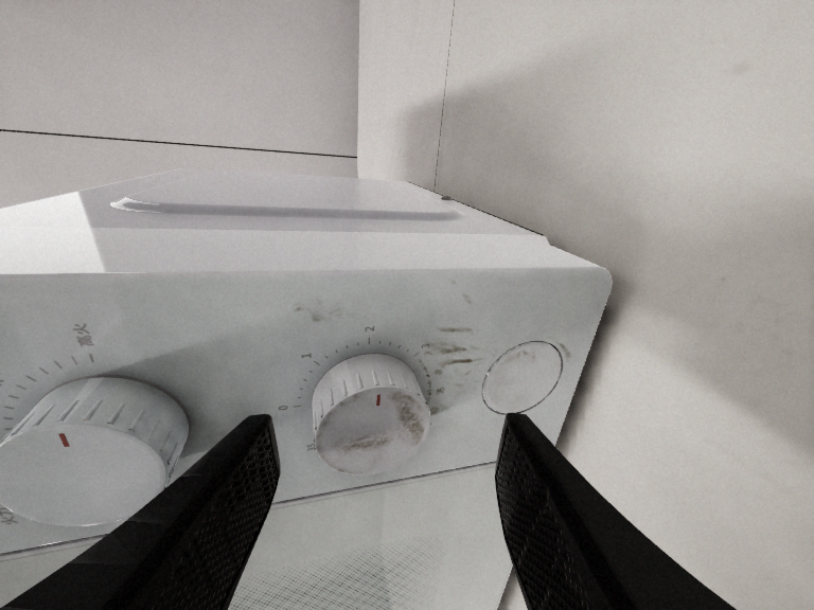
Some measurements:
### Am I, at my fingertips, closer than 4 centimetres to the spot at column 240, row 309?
nope

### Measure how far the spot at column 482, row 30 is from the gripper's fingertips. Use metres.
0.288 metres

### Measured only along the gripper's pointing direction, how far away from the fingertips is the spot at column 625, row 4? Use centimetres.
10.2 centimetres

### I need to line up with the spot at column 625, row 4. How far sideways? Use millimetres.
94 millimetres right

